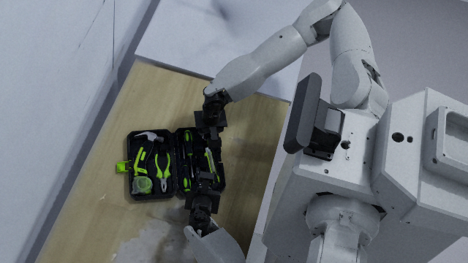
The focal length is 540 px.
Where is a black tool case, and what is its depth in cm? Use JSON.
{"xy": [199, 150], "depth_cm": 183.6}
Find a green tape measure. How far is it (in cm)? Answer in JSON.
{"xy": [144, 182], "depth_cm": 174.2}
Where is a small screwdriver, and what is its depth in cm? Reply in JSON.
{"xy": [186, 180], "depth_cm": 176.1}
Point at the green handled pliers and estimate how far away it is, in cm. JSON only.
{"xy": [167, 174], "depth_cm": 177.6}
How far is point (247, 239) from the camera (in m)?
1.716
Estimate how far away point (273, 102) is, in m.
2.003
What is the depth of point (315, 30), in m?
1.664
